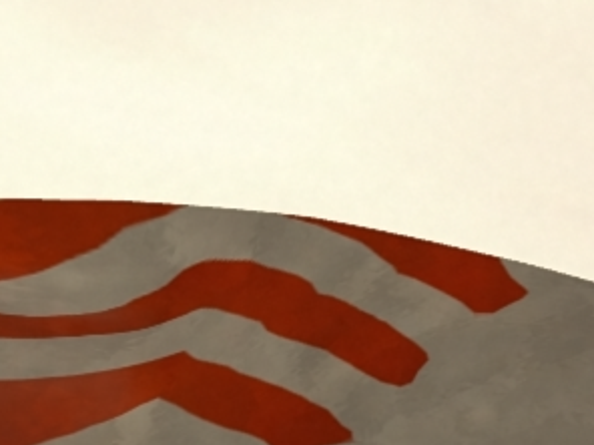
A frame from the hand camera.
Can you tell if the spot at pixel <143, 231> is more than 80 mm away from the camera? Yes or no?
Answer: Yes
What is the depth value of the spot at pixel <147, 419>, in mm? Number only.
Answer: 176
Does the spot at pixel <590, 265> or the spot at pixel <504, 381> sit farther from the camera?
Answer: spot at pixel <504, 381>
Guess how far the spot at pixel <255, 397> is from the lens. Give it in mm. Number only.
Answer: 218
